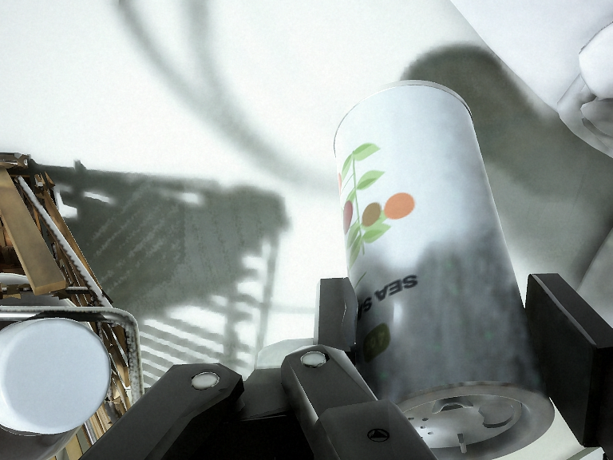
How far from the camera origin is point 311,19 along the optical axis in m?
0.250

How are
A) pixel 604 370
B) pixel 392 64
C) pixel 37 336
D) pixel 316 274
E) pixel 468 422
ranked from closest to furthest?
pixel 604 370 → pixel 468 422 → pixel 37 336 → pixel 392 64 → pixel 316 274

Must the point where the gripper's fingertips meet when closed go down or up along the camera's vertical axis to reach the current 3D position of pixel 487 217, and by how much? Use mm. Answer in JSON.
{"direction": "up", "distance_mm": 22}

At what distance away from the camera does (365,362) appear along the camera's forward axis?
0.153m

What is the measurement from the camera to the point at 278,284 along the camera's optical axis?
0.368m

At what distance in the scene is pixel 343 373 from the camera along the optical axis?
116 mm

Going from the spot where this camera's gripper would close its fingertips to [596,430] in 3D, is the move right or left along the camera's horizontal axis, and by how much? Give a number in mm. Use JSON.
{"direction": "right", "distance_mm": 24}

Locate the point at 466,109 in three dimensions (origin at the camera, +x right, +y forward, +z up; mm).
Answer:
(44, 198, 34)

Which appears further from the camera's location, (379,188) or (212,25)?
(212,25)

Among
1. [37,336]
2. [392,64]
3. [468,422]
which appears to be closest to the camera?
[468,422]

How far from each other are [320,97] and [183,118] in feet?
0.179

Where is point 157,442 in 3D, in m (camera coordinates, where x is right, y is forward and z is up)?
(-0.021, 0.100, -0.030)

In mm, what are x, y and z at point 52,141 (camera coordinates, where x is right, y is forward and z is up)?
(-102, 288, 36)

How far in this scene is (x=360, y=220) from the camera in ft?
0.566

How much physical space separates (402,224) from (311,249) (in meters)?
0.187

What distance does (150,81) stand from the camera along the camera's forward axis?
0.266m

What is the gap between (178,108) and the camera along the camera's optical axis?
0.277 meters

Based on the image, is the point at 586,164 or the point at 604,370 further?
the point at 586,164

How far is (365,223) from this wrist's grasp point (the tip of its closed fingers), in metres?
0.027

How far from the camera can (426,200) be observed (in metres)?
0.165

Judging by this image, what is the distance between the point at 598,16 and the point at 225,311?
239 millimetres

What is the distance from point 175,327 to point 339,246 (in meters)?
0.110

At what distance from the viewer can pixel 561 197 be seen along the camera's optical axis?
1.076ft

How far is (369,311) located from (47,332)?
0.283 feet

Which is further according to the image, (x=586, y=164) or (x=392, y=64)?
(x=586, y=164)

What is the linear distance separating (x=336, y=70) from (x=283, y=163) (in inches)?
2.03

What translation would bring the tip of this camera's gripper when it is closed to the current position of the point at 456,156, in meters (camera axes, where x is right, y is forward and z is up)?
(0.006, 0.007, 0.037)
